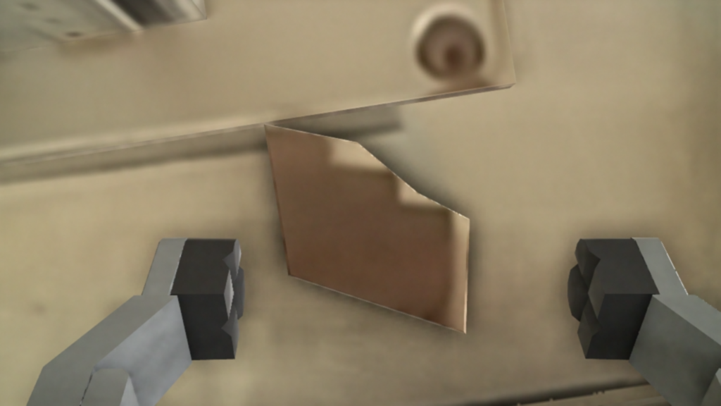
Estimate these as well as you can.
What distance is the point at (299, 144) from the robot's fingertips? A rough figure will do.
About 3 cm

How far does the point at (303, 157) sit from the gripper fingertips? A rough figure will do.
About 3 cm

The point at (350, 201), left of the hand or right of it?
Left

